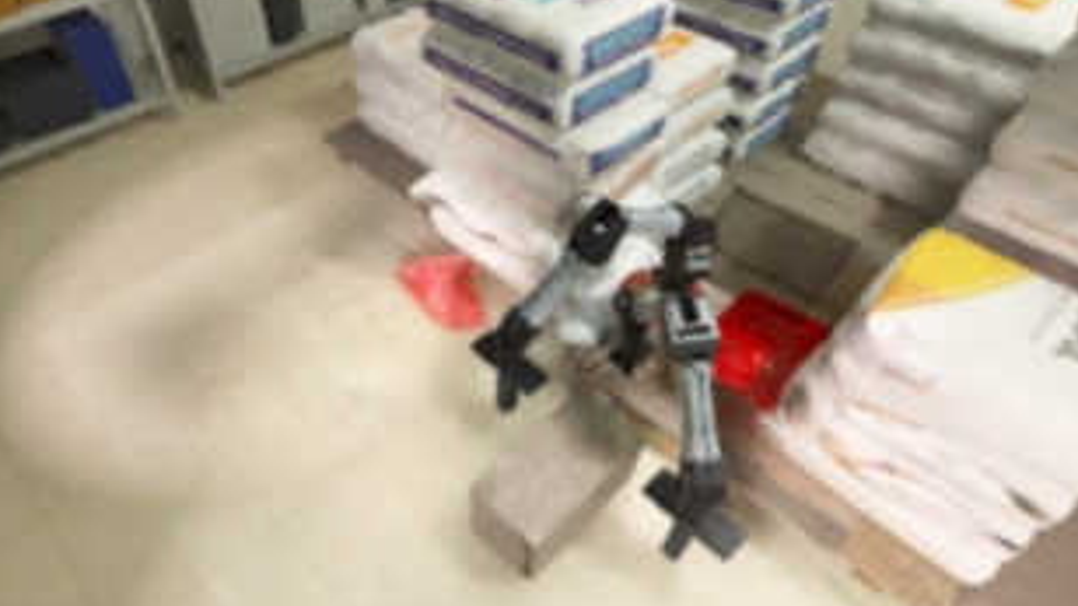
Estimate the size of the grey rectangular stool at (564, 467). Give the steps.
Real size ≈ 42.1 cm
Opposite edges: (490, 542), (619, 413)
Size in the image = √((619 - 490)² + (542 - 413)²) = 182 px
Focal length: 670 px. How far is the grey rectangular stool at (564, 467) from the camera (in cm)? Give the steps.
Depth = focal length · real size / size in the image = 670 · 42.1 / 182 = 155.0 cm
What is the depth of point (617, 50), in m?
1.539
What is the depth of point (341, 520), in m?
1.624
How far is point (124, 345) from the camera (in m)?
2.027
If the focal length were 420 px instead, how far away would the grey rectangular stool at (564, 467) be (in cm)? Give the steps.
Depth = focal length · real size / size in the image = 420 · 42.1 / 182 = 97.2 cm
